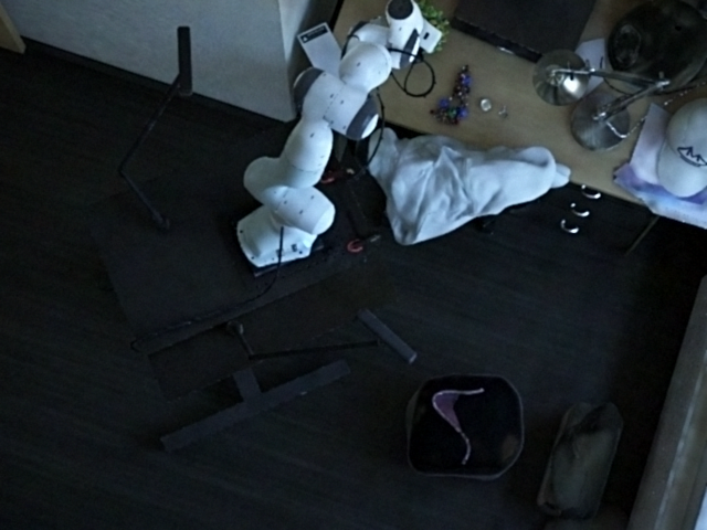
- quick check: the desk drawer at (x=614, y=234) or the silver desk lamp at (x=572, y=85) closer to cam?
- the silver desk lamp
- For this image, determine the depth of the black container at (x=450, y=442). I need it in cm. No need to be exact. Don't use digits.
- four hundred seventy-nine centimetres
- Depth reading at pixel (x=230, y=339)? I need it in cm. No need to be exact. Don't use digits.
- four hundred forty-four centimetres
